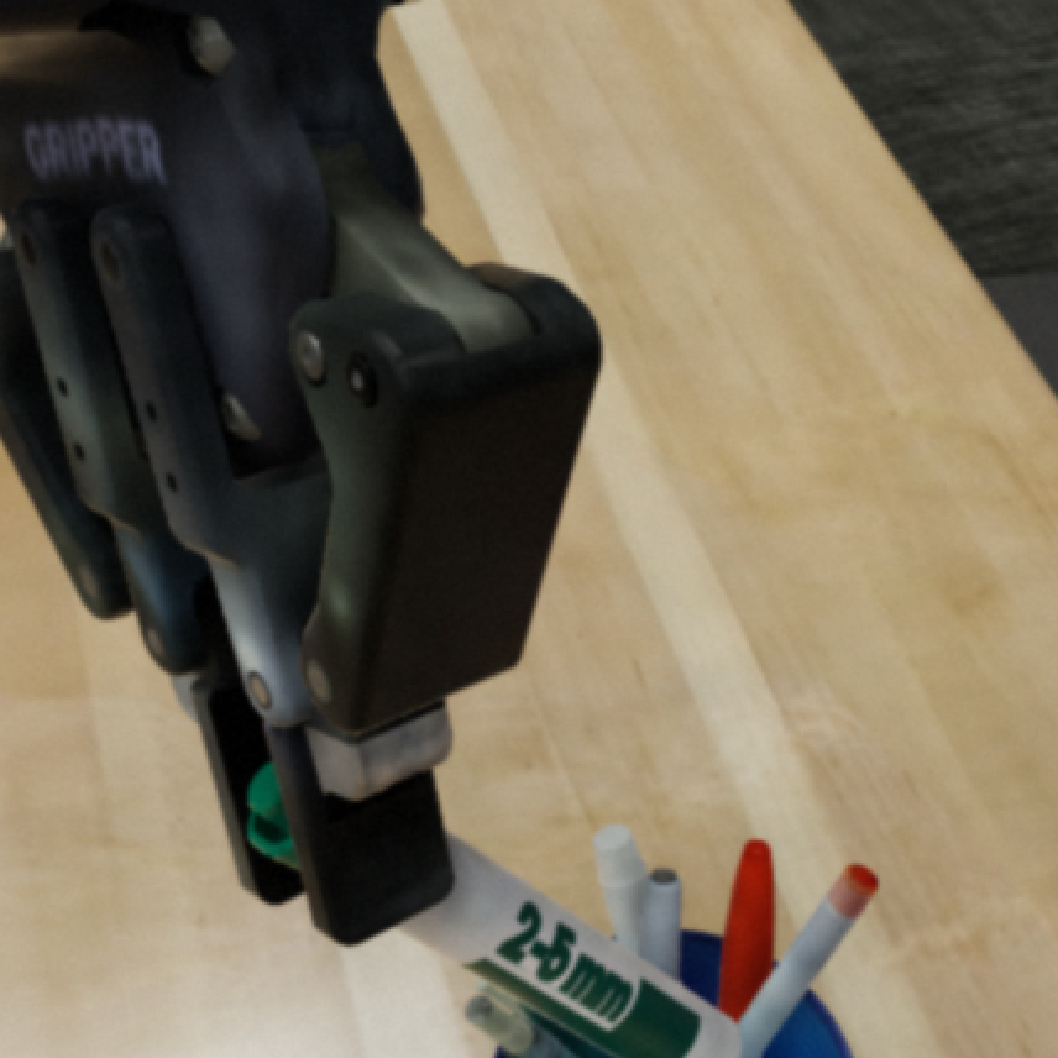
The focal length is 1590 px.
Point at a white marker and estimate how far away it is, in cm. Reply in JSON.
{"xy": [569, 992], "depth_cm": 27.8}
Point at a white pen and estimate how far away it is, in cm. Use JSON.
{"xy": [851, 891], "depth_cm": 32.0}
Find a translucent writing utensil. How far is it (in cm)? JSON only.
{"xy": [510, 1034], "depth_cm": 32.9}
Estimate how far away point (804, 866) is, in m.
0.498
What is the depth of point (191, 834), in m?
0.466
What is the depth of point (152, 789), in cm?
47.3
